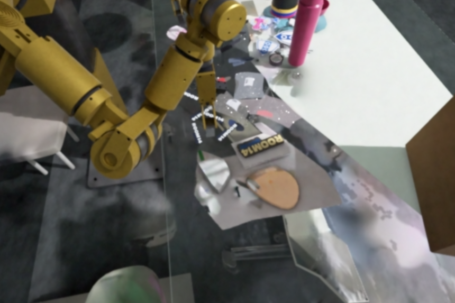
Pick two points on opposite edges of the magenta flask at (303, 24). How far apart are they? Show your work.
Physical span ≈ 6.6 cm
Endpoints: (294, 22), (315, 28)
Span in the image = √((315 - 294)² + (28 - 22)²) = 22 px
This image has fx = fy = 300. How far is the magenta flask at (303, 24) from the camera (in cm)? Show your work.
Depth = focal length · physical span / span in the image = 300 · 6.6 / 22 = 90.0 cm
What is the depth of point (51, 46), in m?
0.508
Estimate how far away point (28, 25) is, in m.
0.962
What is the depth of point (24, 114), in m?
1.512
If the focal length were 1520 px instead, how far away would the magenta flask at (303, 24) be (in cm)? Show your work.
Depth = focal length · physical span / span in the image = 1520 · 6.6 / 22 = 456.0 cm
